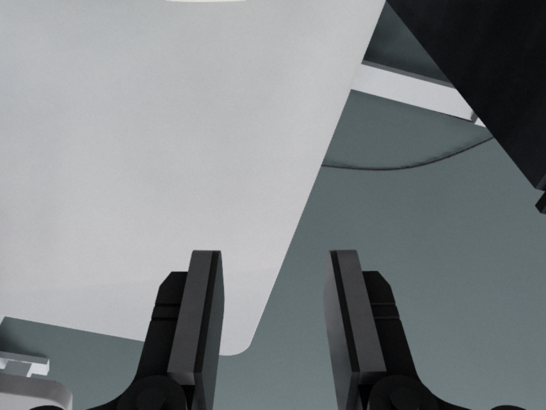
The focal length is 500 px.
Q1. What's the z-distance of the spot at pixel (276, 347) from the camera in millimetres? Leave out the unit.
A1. 1760

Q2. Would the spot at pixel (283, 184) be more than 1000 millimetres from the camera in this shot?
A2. no

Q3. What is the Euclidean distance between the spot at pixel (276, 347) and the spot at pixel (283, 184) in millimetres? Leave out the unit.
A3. 1446

